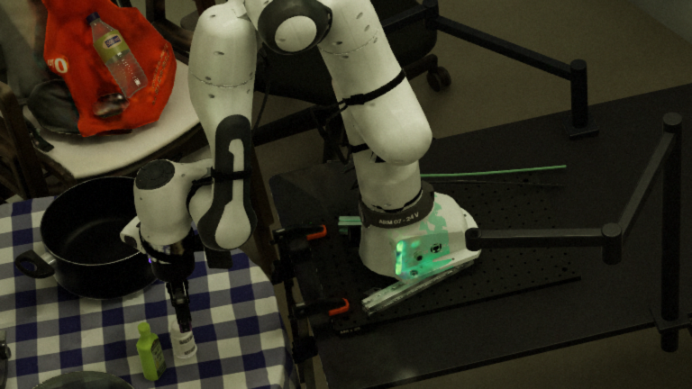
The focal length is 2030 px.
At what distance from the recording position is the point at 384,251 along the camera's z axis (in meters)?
3.640

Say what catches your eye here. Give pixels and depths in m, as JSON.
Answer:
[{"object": "green bottle", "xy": [148, 348], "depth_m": 3.601}, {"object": "water bottle", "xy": [104, 47], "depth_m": 4.472}]

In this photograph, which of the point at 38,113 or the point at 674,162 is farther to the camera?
the point at 38,113

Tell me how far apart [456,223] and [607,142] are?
45.2cm

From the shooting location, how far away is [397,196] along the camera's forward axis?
3.560m

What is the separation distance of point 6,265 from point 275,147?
1.422 meters

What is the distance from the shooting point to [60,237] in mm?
3929

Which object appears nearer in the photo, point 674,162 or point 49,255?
point 674,162

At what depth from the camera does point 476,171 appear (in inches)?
154.30

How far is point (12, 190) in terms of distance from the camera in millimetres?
4643

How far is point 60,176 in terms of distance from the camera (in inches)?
169.18

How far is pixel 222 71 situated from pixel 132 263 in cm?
62.1

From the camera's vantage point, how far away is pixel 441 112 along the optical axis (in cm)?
526.9

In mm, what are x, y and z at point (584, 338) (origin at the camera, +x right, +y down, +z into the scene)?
(418, 252, 3569)

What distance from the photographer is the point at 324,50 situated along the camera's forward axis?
10.974 ft

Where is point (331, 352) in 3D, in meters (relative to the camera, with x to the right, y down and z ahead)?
(-0.026, 0.280, 3.601)

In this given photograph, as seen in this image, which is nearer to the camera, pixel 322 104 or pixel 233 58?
pixel 233 58

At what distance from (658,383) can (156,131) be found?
1.242 meters
